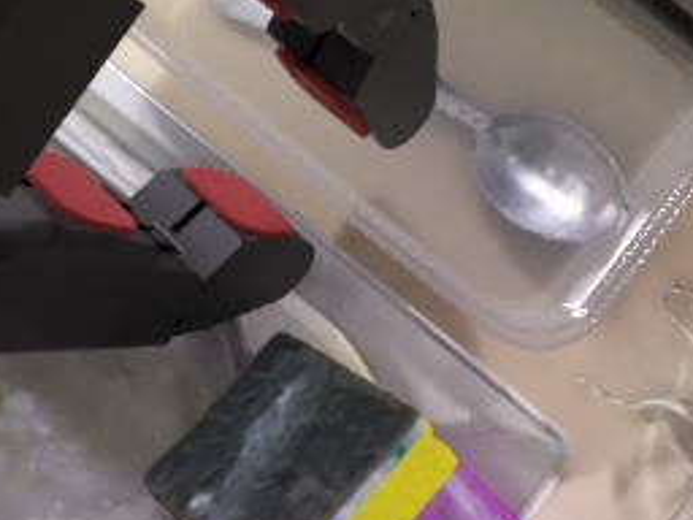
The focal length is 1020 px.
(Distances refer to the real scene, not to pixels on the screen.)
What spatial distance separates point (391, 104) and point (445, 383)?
0.107m

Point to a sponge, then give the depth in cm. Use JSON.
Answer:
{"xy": [309, 464], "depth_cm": 29.1}

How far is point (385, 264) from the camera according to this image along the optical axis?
0.370m

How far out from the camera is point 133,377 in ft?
1.686

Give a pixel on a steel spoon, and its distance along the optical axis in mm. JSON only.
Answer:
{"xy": [548, 193], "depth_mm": 366}

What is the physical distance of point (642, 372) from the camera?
36.5 centimetres

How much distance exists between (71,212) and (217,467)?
0.364 ft

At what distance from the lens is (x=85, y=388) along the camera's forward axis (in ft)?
1.682

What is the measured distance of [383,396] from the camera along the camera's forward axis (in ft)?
0.962

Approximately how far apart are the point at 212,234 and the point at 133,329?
1.48 inches

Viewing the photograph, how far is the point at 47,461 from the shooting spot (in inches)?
19.89

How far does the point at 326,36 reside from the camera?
29.6cm

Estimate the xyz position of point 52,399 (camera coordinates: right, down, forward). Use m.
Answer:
(-0.146, 0.070, 0.511)

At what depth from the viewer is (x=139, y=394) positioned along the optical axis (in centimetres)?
51.2

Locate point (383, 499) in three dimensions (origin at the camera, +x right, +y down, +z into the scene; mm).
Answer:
(10, 65, 276)
